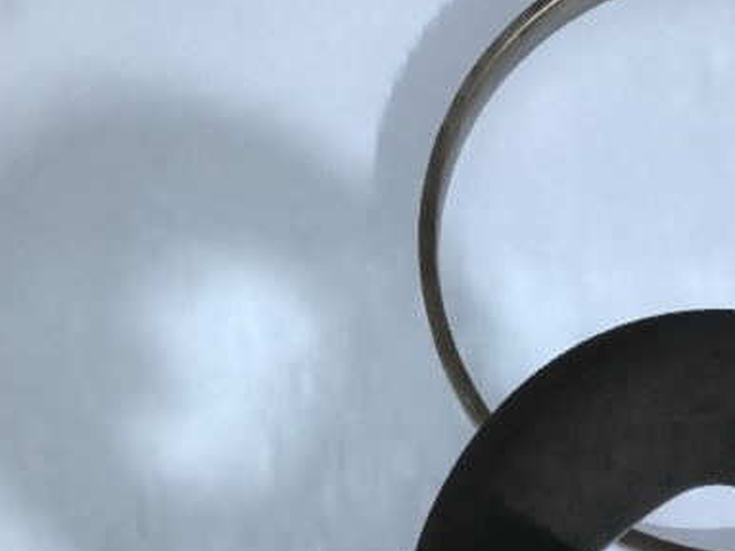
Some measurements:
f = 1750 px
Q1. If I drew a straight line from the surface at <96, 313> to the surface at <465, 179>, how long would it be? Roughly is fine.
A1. 0.04m

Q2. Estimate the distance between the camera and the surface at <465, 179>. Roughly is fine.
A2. 0.17m

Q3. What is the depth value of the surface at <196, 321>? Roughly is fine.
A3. 0.17m

